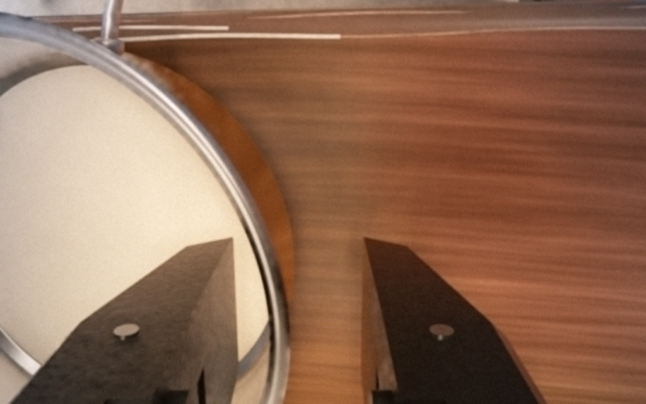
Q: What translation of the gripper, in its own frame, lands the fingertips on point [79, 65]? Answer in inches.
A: In the end effector's frame, the offset from the fingertips to point [79, 65] is 1.8 inches left, 1.5 inches up and 1.2 inches forward.
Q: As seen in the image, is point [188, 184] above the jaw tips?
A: Yes.
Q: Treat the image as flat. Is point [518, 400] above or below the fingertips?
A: In the image, point [518, 400] is below the fingertips.
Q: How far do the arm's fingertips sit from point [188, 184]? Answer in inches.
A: The straight-line distance between the gripper tips and point [188, 184] is 1.5 inches.
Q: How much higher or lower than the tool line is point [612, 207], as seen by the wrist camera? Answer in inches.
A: Viewed through the wrist-mounted camera, point [612, 207] is displaced vertically from the gripper's boresight by 0.5 inches up.
